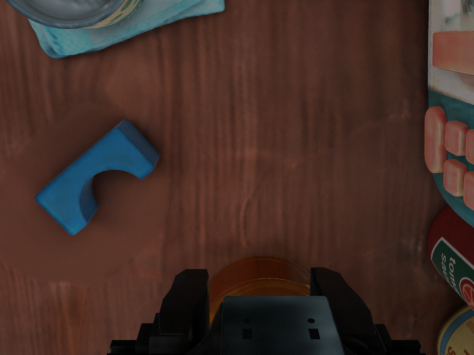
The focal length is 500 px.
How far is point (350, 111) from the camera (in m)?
0.30
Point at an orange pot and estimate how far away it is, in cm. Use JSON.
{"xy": [247, 267], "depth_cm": 30.8}
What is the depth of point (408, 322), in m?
0.34
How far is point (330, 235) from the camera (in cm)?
32.3
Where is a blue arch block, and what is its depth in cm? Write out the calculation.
Position in the image: (73, 203)
Edge pixels: (52, 217), (145, 138)
Span in the image = √((145 − 52)² + (217 − 138)²) = 122 px
True span ≈ 6.9 cm
Distance = focal length × true span ÷ span in the image = 500 × 6.9 ÷ 122 = 28.3 cm
